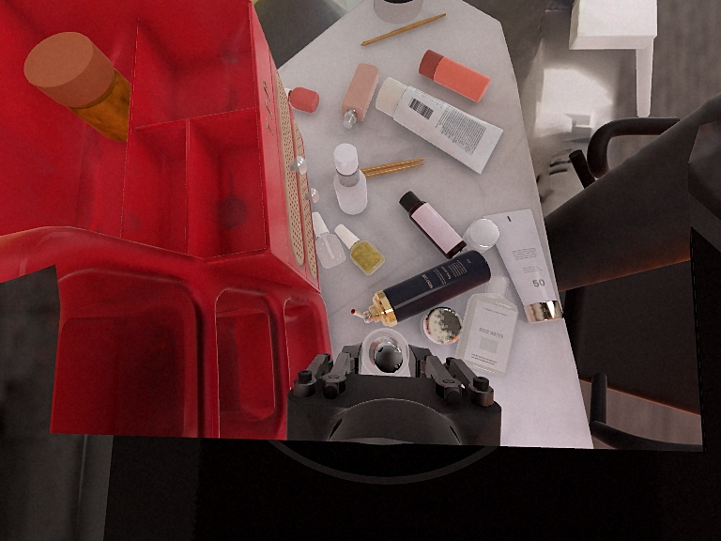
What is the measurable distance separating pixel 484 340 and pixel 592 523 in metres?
0.315

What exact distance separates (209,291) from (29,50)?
243 mm

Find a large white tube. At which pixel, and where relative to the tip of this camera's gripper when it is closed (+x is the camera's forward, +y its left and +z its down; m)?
(422, 107), offset (0.125, -0.062, -0.282)

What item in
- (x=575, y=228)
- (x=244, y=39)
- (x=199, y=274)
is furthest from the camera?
(x=575, y=228)

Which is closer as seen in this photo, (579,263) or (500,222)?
(500,222)

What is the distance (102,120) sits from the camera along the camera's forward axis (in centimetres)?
20.9

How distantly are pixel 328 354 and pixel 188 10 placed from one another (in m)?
0.287

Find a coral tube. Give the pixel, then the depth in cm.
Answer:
(456,74), 37.9 cm

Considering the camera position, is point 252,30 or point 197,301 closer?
point 197,301

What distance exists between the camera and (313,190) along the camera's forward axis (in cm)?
30.3

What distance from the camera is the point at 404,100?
359 millimetres

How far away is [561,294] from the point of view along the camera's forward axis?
30.85 inches

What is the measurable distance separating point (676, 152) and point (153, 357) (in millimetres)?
469

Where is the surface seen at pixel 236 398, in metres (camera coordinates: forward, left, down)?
(0.299, 0.138, 0.142)

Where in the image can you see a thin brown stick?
(392, 32)

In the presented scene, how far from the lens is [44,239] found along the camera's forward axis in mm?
98

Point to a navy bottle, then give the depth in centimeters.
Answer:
(449, 271), 29.9 centimeters

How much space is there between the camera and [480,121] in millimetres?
376

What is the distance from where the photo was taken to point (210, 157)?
21.3cm

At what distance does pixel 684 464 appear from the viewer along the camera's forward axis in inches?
0.52

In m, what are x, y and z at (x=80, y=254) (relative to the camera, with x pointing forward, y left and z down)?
(0.107, 0.111, -0.007)
